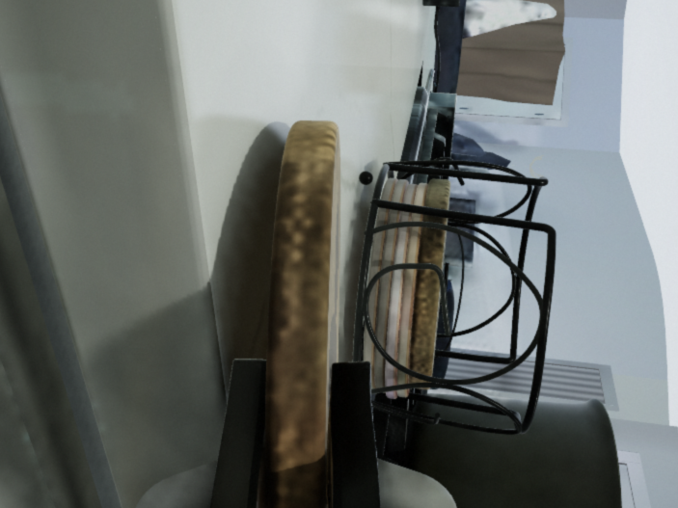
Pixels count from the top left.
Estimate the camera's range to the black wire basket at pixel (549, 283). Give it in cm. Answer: 27.2
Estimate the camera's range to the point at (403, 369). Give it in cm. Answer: 28.8
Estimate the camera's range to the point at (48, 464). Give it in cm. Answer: 19.7
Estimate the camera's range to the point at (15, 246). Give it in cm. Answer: 17.2
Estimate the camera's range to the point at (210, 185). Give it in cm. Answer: 11.9
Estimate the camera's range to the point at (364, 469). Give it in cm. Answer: 11.2
